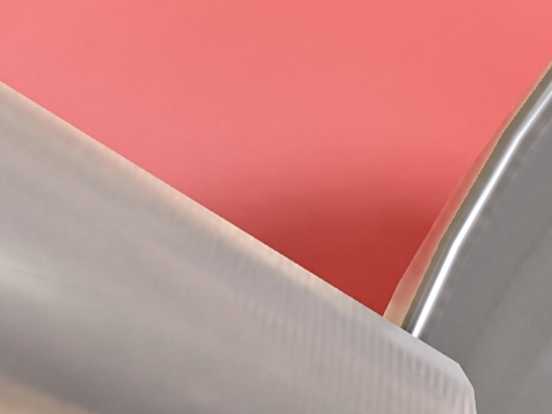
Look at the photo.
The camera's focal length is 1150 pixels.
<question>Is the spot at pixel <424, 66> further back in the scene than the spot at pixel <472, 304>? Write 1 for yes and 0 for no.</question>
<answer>1</answer>
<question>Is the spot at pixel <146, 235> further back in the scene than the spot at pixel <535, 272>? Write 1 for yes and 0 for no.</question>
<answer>0</answer>
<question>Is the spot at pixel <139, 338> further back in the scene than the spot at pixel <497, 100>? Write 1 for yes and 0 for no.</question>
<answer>0</answer>
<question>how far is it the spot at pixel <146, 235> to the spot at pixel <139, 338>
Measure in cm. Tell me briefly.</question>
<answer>About 0.7 centimetres, straight-line.</answer>
